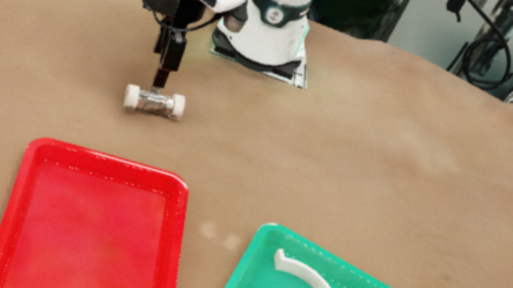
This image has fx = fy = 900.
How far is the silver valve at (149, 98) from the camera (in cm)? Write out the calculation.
Real size ≈ 10.9 cm
Edge pixels: (125, 94), (184, 106)
Apparent size = √((184 - 125)² + (106 - 94)²) = 60 px
Depth = focal length · real size / apparent size = 900 · 10.9 / 60 = 163.5 cm
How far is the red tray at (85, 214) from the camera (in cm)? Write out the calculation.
Real size ≈ 26.6 cm
Edge pixels: (2, 218), (179, 263)
Apparent size = √((179 - 2)² + (263 - 218)²) = 183 px
Depth = focal length · real size / apparent size = 900 · 26.6 / 183 = 130.8 cm
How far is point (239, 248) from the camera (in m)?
1.440
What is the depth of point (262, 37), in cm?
175.8
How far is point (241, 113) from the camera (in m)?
1.686
